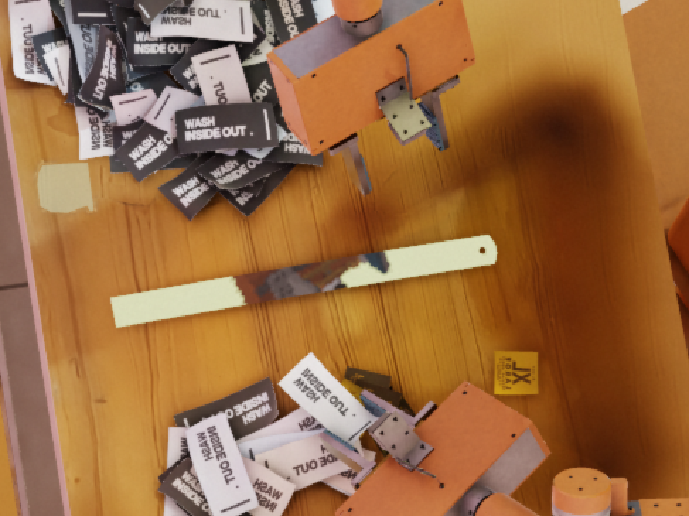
What's the depth of the white tag seen at <330, 402> in this frame? Use a full sentence.
The distance between the lens and the white tag seen at <330, 402> is 3.77m.
What's the camera depth reading for the black tag seen at <214, 133>? Use a full sentence.
The estimated depth of the black tag seen at <214, 133> from the camera is 3.88m.
Distance of the surface at <568, 85> from camera < 9m? (Y/N)
Y.
What's the distance to the surface at <174, 259> from the camera position? Use a full sentence.
The camera depth at the surface at <174, 259> is 3.87m.
